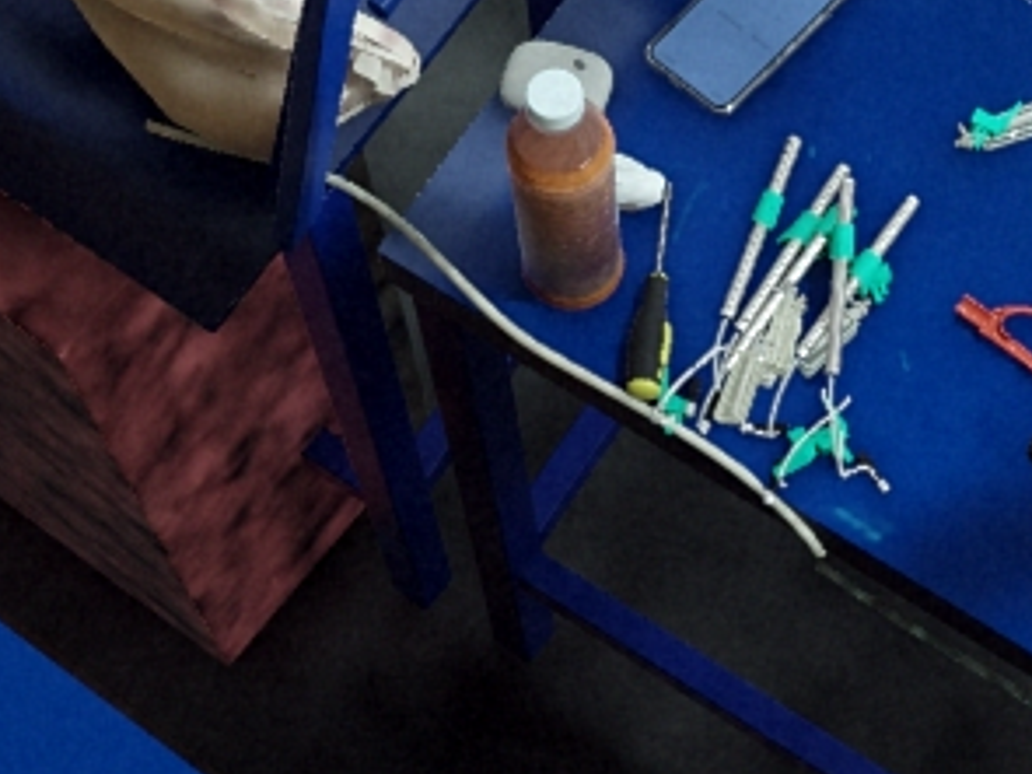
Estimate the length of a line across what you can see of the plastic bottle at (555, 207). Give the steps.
Real span: about 6.0 cm
Edge pixels: (514, 212), (618, 200)
Span in the image = sqrt((618 - 514)^2 + (212 - 200)^2) = 105 px
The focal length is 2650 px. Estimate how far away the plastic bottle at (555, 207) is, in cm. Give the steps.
Distance = focal length * real span / span in the image = 2650 * 6.0 / 105 = 151.4 cm
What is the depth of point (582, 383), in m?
1.624
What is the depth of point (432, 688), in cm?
232.0
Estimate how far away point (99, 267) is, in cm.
174.7
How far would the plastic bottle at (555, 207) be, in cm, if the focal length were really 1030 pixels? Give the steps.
Distance = focal length * real span / span in the image = 1030 * 6.0 / 105 = 58.9 cm
